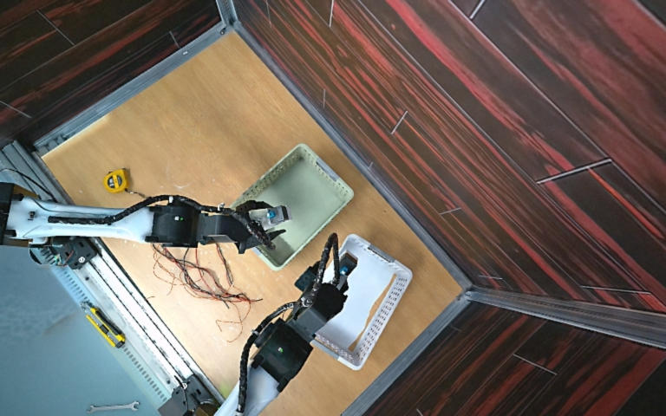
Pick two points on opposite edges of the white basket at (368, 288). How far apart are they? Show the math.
Physical size ≈ 29.7 cm
Opposite edges: (326, 352), (382, 251)
Apparent size = √((382 − 326)² + (352 − 251)²) = 115 px
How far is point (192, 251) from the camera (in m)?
0.851
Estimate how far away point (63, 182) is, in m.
0.845
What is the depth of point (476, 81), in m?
0.405
